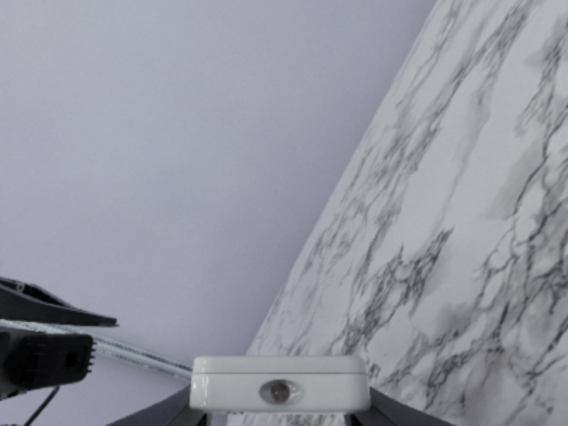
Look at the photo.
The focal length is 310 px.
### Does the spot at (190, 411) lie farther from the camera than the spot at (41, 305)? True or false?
False

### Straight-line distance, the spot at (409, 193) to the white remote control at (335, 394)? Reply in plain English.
The spot at (409, 193) and the white remote control at (335, 394) are 0.257 m apart.

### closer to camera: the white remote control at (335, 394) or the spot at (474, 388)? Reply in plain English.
Of the white remote control at (335, 394) and the spot at (474, 388), the one in front from the camera's view is the white remote control at (335, 394).

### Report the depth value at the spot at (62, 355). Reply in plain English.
From the lens, the spot at (62, 355) is about 0.221 m away.

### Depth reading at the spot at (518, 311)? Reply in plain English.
The camera's distance to the spot at (518, 311) comes out to 0.161 m.

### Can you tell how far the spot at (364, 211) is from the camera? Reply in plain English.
By my estimate, the spot at (364, 211) is 0.392 m from the camera.

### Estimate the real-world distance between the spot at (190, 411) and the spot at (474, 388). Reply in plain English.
The 3D distance between the spot at (190, 411) and the spot at (474, 388) comes to 0.154 m.

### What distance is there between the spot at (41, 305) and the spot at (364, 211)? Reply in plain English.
A straight line from the spot at (41, 305) to the spot at (364, 211) would be 0.333 m long.

